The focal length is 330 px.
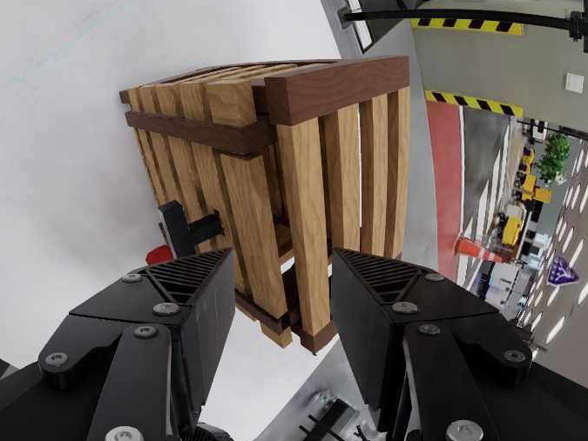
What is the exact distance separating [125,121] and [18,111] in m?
0.10

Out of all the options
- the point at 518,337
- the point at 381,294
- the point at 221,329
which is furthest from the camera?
the point at 221,329

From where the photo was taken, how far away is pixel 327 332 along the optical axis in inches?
8.07

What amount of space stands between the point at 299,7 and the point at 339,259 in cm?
40.2

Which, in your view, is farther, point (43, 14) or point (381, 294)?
point (43, 14)

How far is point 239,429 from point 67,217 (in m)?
0.56

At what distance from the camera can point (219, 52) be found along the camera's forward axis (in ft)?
1.07

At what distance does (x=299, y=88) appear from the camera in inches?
4.83

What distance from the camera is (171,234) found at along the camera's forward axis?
17.1 cm

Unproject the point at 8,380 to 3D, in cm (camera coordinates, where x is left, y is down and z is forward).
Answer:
(4.3, 2.5, 3.3)

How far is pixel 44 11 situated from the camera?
184 millimetres

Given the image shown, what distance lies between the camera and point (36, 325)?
25.9 cm

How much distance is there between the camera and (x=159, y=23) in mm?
266

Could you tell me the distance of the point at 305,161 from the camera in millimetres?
138

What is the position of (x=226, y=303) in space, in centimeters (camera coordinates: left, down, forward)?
(2.1, 2.7, 10.2)

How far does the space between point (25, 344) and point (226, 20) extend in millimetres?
416

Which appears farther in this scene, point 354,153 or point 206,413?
point 206,413
